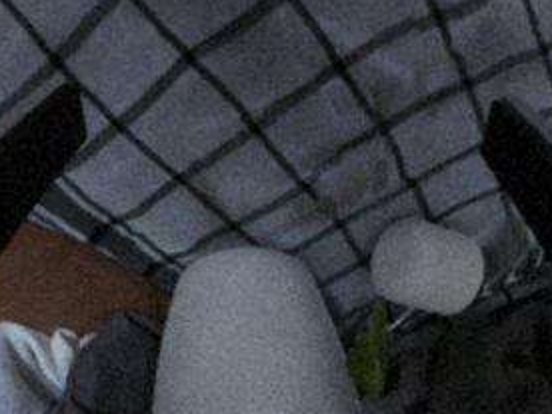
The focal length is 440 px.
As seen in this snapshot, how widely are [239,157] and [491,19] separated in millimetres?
175

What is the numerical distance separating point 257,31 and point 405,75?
91 mm

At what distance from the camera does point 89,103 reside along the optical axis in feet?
0.769

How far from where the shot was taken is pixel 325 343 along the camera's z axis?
10.94 inches

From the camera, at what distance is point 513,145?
69 millimetres

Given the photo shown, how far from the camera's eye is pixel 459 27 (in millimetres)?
221

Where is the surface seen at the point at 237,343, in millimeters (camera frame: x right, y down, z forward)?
(-24, 82, 256)

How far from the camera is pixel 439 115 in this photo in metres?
0.264

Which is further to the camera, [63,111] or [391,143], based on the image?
[391,143]

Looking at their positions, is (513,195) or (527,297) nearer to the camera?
(513,195)

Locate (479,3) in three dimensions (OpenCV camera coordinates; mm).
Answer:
(114, -113, 210)

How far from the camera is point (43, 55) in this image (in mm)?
209

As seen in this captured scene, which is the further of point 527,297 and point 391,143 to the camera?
point 527,297

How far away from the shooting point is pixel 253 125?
10.12 inches

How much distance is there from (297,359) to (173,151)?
14.6cm

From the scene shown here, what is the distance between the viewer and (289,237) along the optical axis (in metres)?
0.327

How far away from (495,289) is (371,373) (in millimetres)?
208
